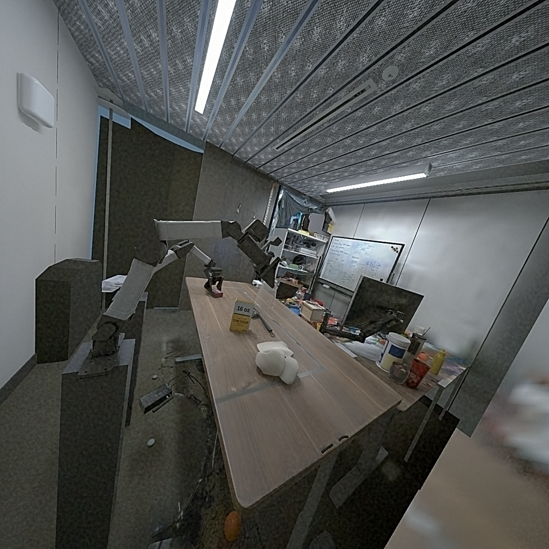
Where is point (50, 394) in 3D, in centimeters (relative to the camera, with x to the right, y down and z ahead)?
(-152.5, 81.4, 115.0)

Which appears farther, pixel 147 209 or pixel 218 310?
pixel 147 209

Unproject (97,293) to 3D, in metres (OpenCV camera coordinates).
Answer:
(-1.965, 0.211, 1.876)

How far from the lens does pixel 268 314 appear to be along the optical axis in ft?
3.867

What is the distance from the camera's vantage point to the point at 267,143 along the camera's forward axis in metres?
1.927

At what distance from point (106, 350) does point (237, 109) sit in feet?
6.534

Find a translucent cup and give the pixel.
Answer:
(265, 296)

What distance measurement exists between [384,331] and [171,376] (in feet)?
6.024

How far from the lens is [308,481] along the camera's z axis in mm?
1049

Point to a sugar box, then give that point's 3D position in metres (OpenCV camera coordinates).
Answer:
(245, 318), at (-0.150, 0.224, 0.867)

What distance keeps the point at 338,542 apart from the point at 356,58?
2.522 meters

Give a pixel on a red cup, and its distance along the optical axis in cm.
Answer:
[417,367], 90.8 cm

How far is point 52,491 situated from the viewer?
0.786 m

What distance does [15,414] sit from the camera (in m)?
1.008

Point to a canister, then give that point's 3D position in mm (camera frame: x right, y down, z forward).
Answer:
[399,343], at (721, 402, 978)

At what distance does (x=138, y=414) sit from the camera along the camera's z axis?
1.163 meters

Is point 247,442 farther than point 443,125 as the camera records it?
No

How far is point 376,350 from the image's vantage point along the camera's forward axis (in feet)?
4.043

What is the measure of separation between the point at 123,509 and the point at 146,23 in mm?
2606

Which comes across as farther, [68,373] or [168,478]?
[168,478]

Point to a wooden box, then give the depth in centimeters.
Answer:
[311,310], 130.1 centimeters

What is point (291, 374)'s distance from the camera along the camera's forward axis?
2.038 feet
